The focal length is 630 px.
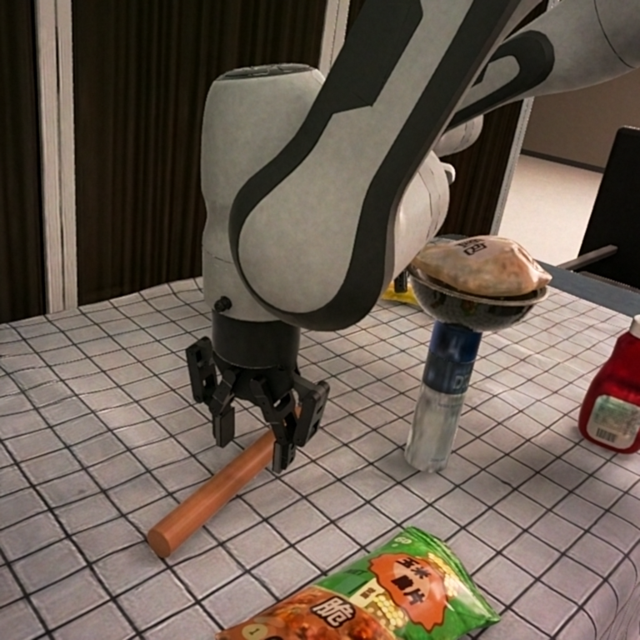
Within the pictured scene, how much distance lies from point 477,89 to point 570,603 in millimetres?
555

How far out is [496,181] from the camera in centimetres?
183.8

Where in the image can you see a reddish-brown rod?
(185, 514)

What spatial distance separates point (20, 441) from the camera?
60.8 cm

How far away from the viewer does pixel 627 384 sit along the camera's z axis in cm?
69.5

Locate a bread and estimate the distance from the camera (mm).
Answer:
[482, 267], 532 mm

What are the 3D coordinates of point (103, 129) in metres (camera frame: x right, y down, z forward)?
(-0.298, -0.262, 0.867)

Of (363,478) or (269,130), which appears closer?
(269,130)

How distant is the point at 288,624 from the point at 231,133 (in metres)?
0.332

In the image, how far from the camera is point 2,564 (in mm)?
475

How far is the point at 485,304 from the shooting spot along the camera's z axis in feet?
1.736

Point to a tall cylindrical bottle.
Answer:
(431, 434)

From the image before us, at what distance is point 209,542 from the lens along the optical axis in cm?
52.3

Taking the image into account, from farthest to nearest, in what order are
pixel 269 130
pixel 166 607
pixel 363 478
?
pixel 363 478 → pixel 166 607 → pixel 269 130

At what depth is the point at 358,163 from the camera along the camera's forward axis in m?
0.309

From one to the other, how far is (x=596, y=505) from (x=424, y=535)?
0.207 m

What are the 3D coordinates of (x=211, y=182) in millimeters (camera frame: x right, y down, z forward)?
(-76, -96, 439)

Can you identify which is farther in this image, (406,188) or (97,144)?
(97,144)

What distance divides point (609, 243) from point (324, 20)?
141.7cm

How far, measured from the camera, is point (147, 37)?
34.02 inches
